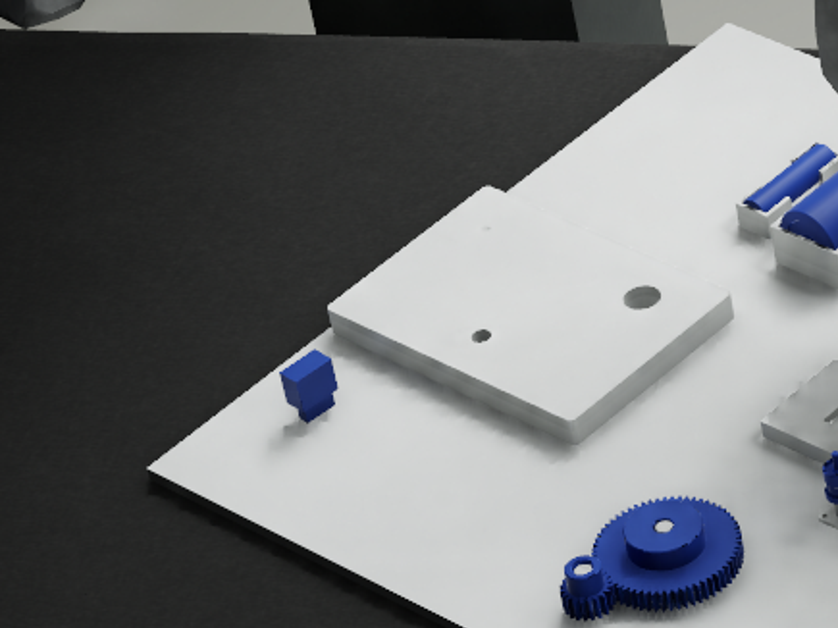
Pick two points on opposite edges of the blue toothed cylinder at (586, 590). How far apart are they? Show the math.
Physical span ≈ 2.7 cm
Endpoints: (579, 556), (592, 620)
Span in the image = √((592 − 579)² + (620 − 556)²) = 65 px
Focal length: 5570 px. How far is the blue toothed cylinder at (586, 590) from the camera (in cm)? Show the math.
Distance from the camera = focal length × physical span ÷ span in the image = 5570 × 2.7 ÷ 65 = 231.4 cm
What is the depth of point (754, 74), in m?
2.584
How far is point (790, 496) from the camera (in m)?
2.344
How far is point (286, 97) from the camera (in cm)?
263.4
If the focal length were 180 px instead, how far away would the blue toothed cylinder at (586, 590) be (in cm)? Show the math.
Distance from the camera = focal length × physical span ÷ span in the image = 180 × 2.7 ÷ 65 = 7.5 cm
